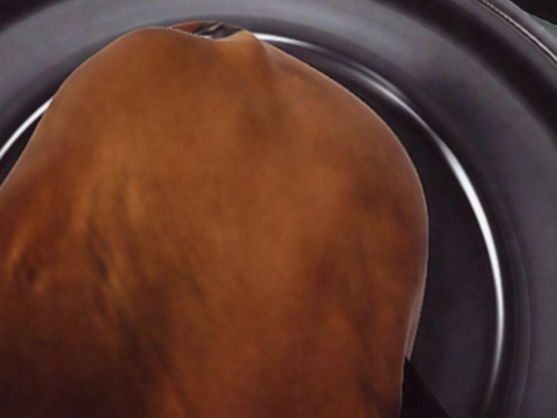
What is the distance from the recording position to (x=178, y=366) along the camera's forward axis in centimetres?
12.1

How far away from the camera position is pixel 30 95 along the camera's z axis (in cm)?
26.0

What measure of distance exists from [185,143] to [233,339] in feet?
0.069

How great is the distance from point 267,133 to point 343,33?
0.435 feet

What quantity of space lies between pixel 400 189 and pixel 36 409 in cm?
4.8

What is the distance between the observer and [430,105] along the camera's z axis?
0.263 m

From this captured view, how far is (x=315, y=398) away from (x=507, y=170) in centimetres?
13.5

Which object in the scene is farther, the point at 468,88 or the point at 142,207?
the point at 468,88

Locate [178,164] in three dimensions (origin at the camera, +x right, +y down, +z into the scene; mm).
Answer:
(-10, -5, 118)

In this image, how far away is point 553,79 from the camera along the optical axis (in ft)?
0.622

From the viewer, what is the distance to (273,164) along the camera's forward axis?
120 millimetres

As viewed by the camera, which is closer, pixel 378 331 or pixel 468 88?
pixel 378 331

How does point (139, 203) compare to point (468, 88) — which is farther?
point (468, 88)

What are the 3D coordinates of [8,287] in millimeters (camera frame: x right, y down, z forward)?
(-29, 8, 122)

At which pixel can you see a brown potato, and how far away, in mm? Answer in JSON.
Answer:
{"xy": [132, 313], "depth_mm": 120}

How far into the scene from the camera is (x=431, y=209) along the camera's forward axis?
10.56 inches

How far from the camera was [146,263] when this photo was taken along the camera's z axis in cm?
11.8

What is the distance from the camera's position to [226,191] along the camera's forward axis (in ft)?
0.389
